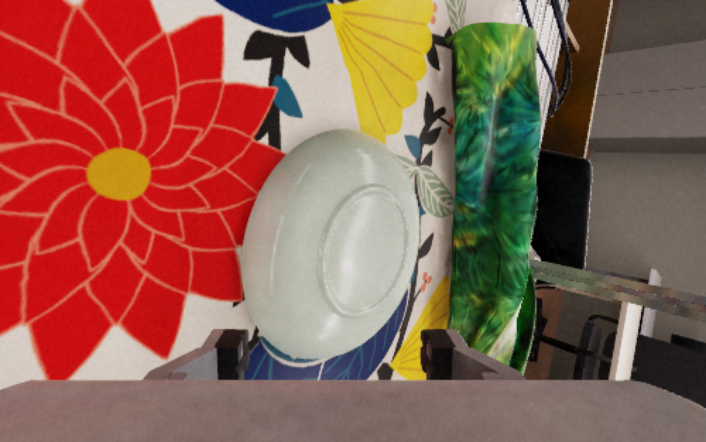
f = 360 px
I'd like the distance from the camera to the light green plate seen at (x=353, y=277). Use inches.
~11.0in.

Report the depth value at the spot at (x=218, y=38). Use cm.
~20.4cm.

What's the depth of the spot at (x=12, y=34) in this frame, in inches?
~5.5in.

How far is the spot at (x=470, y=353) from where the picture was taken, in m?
~0.139m.

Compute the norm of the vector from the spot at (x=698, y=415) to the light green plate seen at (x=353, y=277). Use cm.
~20.1cm.

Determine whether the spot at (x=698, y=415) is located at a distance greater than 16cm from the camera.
No.

